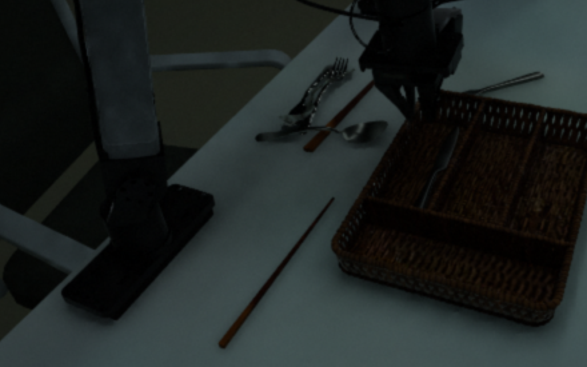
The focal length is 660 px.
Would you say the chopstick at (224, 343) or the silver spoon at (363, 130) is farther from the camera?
the silver spoon
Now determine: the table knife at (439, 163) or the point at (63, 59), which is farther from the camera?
the point at (63, 59)
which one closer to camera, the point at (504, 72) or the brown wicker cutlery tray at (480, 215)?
the brown wicker cutlery tray at (480, 215)
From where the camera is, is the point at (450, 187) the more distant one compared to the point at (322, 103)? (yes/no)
no
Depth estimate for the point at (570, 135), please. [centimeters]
about 86.7 cm
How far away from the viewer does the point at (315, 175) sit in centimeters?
about 87.2 cm
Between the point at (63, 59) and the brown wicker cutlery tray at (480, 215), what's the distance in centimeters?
about 93.5 cm
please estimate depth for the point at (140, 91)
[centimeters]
about 63.8 cm
